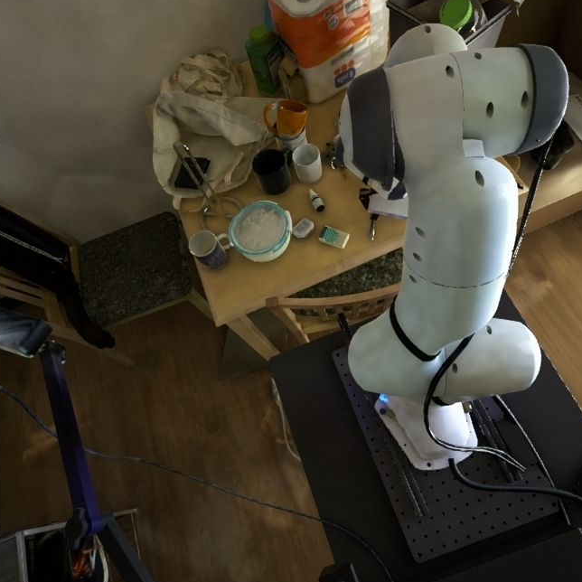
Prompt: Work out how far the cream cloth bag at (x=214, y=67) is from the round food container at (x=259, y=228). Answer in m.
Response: 0.61

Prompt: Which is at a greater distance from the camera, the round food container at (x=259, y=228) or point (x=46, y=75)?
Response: point (x=46, y=75)

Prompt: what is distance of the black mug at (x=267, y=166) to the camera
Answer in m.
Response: 1.23

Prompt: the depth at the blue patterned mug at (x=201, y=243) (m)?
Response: 1.14

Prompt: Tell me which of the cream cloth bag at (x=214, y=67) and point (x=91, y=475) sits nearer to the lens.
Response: cream cloth bag at (x=214, y=67)

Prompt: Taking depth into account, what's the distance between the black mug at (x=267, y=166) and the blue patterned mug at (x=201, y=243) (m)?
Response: 0.31

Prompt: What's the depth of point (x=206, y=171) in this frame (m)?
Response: 1.28

